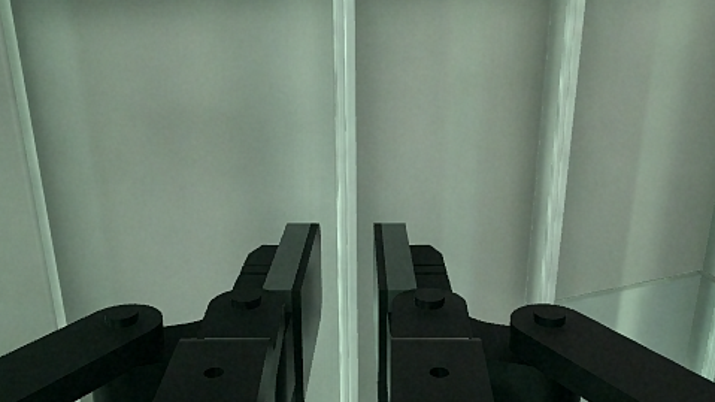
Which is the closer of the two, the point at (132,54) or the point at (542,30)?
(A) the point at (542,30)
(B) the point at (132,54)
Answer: B
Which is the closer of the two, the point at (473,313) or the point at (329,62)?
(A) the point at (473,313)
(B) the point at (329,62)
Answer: B
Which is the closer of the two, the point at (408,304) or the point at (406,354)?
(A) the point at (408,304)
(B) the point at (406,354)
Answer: B
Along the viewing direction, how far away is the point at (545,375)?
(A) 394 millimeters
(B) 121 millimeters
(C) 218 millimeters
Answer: B
